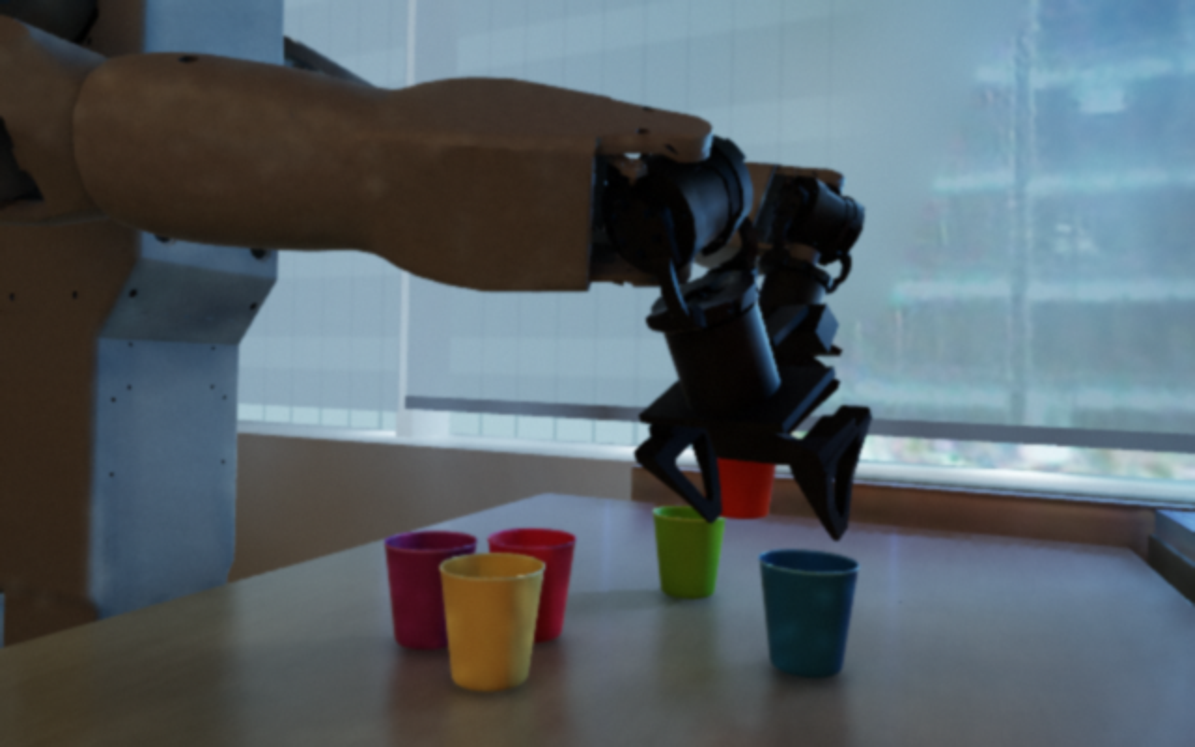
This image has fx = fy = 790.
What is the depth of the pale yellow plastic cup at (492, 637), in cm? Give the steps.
Physical size ≈ 10.3 cm
Edges: (492, 552), (492, 690)
Apparent size = 690 - 552 = 138 px
Distance = focal length * physical size / apparent size = 790 * 10.3 / 138 = 59.0 cm
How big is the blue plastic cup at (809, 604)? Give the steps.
Physical size ≈ 10.2 cm
Edges: (809, 551), (809, 677)
Apparent size = 677 - 551 = 126 px
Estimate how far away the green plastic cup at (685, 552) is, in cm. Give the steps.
Physical size ≈ 6.3 cm
Edges: (657, 552), (720, 552)
Apparent size = 720 - 657 = 63 px
Distance = focal length * physical size / apparent size = 790 * 6.3 / 63 = 79.0 cm
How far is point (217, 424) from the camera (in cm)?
92.4
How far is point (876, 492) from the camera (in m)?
1.220
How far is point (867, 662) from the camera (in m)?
0.623
